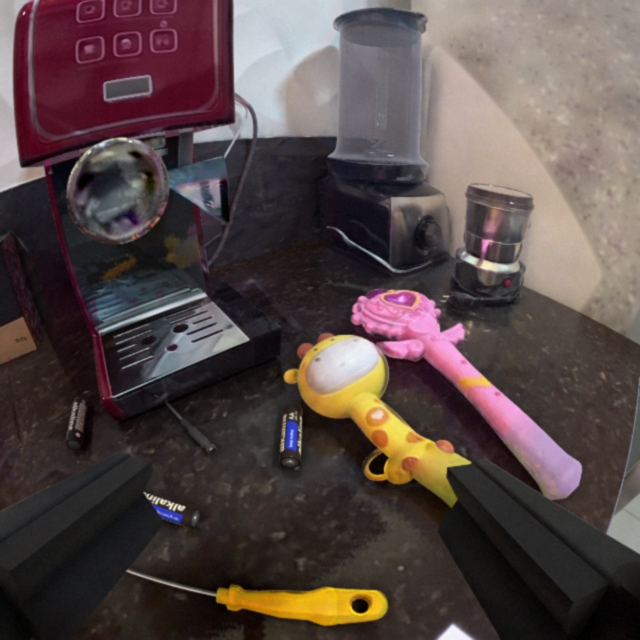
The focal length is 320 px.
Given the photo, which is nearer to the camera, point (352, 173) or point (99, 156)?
point (99, 156)

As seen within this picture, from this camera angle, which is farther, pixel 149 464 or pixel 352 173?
pixel 352 173

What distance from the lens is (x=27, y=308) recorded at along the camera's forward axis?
0.29 meters

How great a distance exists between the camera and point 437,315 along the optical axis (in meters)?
0.33

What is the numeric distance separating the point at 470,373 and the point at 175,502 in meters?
0.23

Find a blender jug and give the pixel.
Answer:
(378, 121)

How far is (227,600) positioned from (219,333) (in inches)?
8.00

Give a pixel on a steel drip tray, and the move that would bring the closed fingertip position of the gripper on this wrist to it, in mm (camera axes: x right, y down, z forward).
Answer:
(117, 378), offset (-150, -5, 125)

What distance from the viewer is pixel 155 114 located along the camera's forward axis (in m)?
0.14

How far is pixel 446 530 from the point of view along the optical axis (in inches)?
2.73

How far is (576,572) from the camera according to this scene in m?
0.03

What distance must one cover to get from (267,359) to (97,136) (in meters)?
0.22

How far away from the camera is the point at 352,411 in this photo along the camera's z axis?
0.21 m

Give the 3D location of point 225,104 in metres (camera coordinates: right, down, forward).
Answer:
(-0.058, -0.132, 0.163)

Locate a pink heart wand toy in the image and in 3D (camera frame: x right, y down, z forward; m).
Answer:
(557,474), at (0.150, 0.098, 0.150)

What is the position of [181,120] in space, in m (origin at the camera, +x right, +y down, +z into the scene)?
(-0.080, -0.116, 0.152)

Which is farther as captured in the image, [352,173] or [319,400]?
[352,173]

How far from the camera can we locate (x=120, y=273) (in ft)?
0.85

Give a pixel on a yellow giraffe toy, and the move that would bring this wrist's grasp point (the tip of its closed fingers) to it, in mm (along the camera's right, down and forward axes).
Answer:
(334, 364), offset (16, -20, 125)

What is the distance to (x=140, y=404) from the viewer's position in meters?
0.22

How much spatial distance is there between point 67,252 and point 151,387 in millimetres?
143
